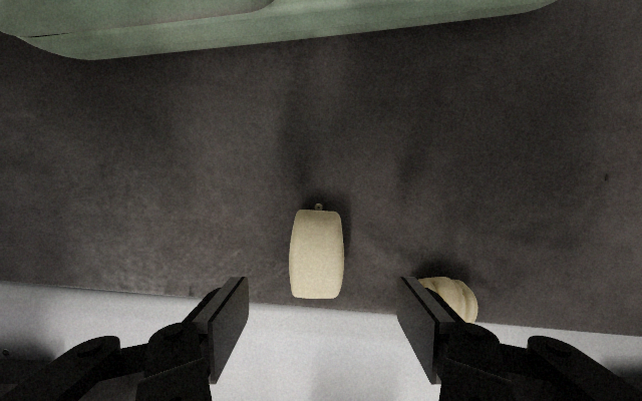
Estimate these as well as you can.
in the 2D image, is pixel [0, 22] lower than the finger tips No.
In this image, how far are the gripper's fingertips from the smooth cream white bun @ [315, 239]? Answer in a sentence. The straight-line distance between the gripper tips and the smooth cream white bun @ [315, 239] is 46 mm.
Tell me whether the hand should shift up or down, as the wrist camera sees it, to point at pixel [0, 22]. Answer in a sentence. In the wrist camera frame, the gripper points at pixel [0, 22] by going up.
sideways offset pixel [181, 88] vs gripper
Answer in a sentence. Compared with the fingertips, pixel [181, 88] sits off to the side by 107 mm left.
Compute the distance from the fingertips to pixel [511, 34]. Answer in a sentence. The separation between the fingertips and pixel [511, 34] measures 230 mm.
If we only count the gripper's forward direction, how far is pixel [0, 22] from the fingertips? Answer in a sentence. Ignoring sideways offset, pixel [0, 22] is ahead of the fingertips along the gripper's pointing direction by 14 mm.
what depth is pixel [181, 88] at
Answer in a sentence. Pixel [181, 88] sits 185 mm from the camera.
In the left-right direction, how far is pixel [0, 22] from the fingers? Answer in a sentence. To be in line with pixel [0, 22], the fingertips should slide 152 mm left.
